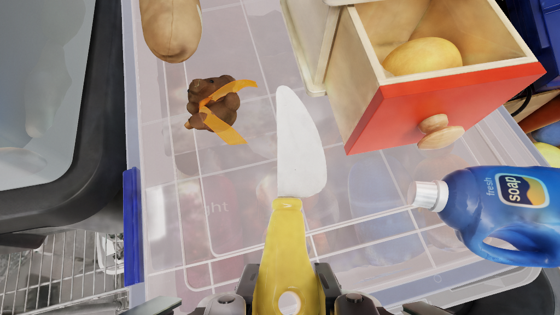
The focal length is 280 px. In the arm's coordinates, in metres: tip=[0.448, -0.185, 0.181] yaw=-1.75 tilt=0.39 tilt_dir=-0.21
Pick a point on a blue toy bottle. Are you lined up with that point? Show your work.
Blue toy bottle: at (512, 205)
Spot straight below the gripper: (282, 285)
Gap right in the image ≈ 0.160 m
Gap up in the image ≈ 0.050 m
Image right, in the arm's axes = (cos(yaw), sin(yaw)) = (cos(-1.75), sin(-1.75)) = (-0.178, -0.984)
Image up, in the arm's axes = (-sin(yaw), cos(yaw)) = (0.984, -0.178)
Move = gap right * image right + gap up * image up = 0.160 * (-0.178, -0.984) + 0.050 * (0.984, -0.178) = (0.021, -0.166) m
Target = tip + move = (0.448, -0.185) + (0.021, -0.166) = (0.469, -0.351) m
Distance to move = sqrt(0.021^2 + (-0.166)^2) = 0.167 m
Lined up (within 0.02 m)? 0.167 >= 0.02, so no
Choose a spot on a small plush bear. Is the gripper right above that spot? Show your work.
Small plush bear: at (209, 103)
Spot straight below the gripper: (282, 285)
Gap right in the image ≈ -0.068 m
Gap up in the image ≈ 0.149 m
Image right, in the arm's axes = (cos(yaw), sin(yaw)) = (cos(-1.75), sin(-1.75)) = (-0.178, -0.984)
Image up, in the arm's axes = (-sin(yaw), cos(yaw)) = (0.984, -0.178)
Move = gap right * image right + gap up * image up = -0.068 * (-0.178, -0.984) + 0.149 * (0.984, -0.178) = (0.159, 0.040) m
Target = tip + move = (0.448, -0.185) + (0.159, 0.040) = (0.607, -0.145) m
Distance to move = sqrt(0.159^2 + 0.040^2) = 0.164 m
Lined up (within 0.02 m)? 0.164 >= 0.02, so no
